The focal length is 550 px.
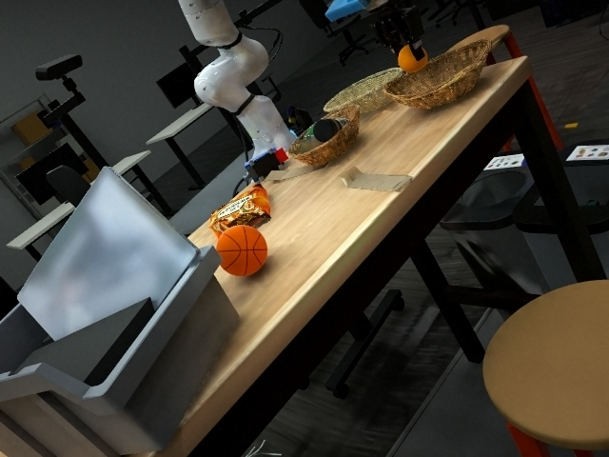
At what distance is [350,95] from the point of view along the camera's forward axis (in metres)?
1.478

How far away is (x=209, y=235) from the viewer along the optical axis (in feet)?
4.056

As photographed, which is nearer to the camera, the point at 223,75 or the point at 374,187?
the point at 374,187

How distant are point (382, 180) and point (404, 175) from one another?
0.168 ft

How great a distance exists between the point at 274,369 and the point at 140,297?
8.50 inches

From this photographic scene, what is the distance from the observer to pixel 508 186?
191.1 centimetres

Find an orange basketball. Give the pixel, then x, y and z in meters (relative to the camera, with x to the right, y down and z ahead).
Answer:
[233,245], at (-0.114, 0.027, 0.887)

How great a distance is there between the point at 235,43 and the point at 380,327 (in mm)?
1269

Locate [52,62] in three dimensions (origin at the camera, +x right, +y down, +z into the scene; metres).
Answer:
(-0.605, -0.399, 1.320)

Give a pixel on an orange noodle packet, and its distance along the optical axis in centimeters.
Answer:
(248, 213), 110.7 centimeters

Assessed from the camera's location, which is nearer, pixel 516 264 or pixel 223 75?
pixel 223 75

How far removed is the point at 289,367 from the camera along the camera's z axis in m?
0.787

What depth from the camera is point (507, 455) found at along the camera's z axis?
1.557m

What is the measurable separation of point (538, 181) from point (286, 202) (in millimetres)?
567

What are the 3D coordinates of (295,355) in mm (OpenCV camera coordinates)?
(-13, 183, 793)

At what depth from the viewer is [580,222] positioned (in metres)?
1.265

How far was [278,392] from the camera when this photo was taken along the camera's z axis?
77.6cm

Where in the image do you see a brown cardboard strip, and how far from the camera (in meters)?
[304, 169], 1.261 meters

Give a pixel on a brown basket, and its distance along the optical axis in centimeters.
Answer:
(440, 89), 106.3 centimeters

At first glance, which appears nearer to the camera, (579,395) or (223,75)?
(579,395)

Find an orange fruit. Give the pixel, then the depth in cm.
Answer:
[406,63], 111.9 cm

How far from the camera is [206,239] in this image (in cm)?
122.8
